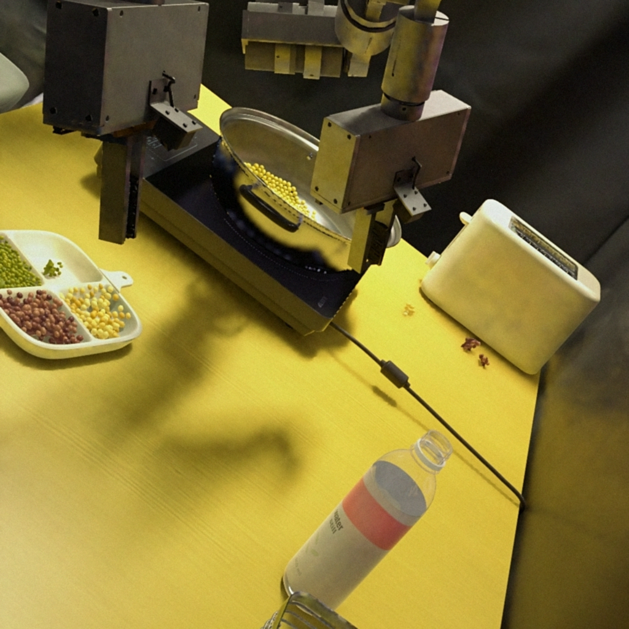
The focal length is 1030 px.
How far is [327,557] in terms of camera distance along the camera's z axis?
2.862ft

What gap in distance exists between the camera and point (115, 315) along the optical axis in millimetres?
1056

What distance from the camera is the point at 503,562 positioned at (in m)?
1.162

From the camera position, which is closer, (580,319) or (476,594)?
(476,594)

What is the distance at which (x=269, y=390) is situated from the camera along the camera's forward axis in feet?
3.771

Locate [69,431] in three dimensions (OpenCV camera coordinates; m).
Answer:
(-0.213, 0.102, 0.901)

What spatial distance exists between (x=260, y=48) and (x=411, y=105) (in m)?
0.295

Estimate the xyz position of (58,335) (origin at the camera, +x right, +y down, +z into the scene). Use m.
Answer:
(-0.240, 0.020, 0.971)

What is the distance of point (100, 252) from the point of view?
1164mm

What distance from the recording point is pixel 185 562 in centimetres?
86.1

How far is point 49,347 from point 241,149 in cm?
55.3

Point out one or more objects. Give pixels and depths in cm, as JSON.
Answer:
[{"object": "bottle", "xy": [389, 498], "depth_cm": 83.7}, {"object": "white toaster", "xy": [476, 273], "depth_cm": 159.4}, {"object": "silver wire utensil holder", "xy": [339, 619], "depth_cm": 74.8}, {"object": "black power cord", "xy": [389, 371], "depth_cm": 128.6}]

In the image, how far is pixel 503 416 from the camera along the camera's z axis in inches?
57.85

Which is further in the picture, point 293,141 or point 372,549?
point 293,141

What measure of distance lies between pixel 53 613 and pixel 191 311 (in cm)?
49.5

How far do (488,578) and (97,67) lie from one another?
28.01 inches

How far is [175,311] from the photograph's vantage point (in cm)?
116.0
